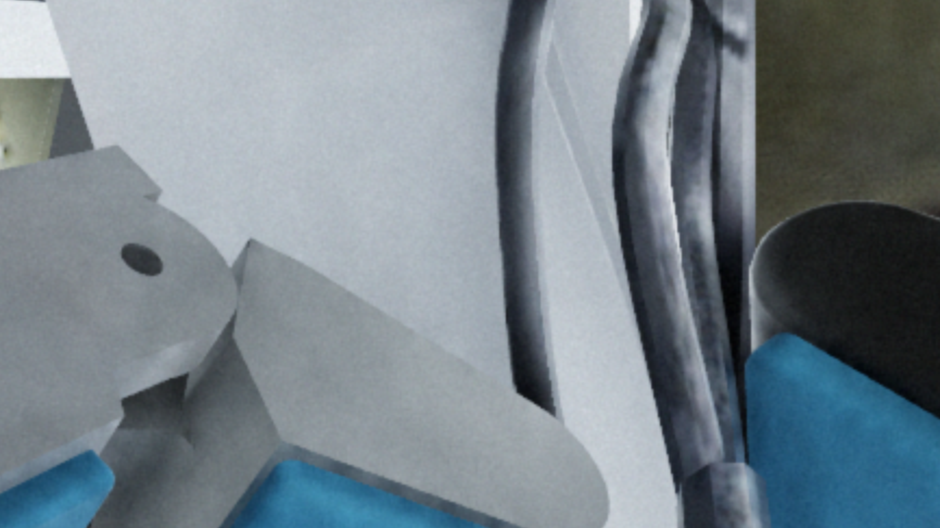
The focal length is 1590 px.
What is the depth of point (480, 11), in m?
0.21
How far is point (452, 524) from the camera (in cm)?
10.4
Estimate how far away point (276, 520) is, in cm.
10.0
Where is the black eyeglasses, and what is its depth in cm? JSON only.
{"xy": [572, 179], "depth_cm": 13.1}
